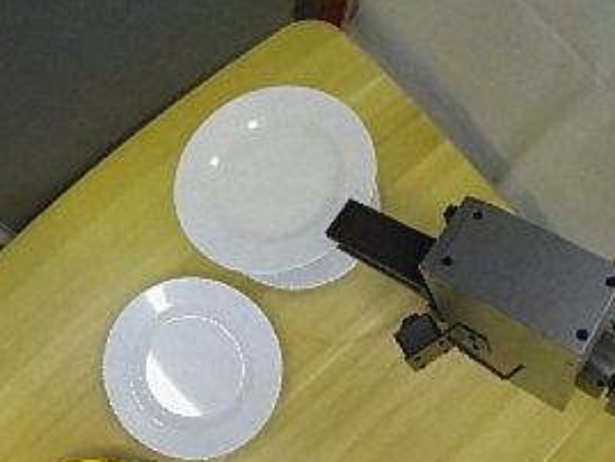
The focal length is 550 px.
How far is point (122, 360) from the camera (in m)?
0.410
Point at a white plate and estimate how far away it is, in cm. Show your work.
Position in the image: (264, 186)
Endpoints: (213, 260), (333, 97)
Apparent span = sqrt((333 - 213)**2 + (260 - 97)**2) = 202 px
Real span ~ 14.3 cm
Distance = focal length * real span / apparent span = 550 * 14.3 / 202 = 38.9 cm
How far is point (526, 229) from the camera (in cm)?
23.4
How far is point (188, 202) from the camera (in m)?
0.373
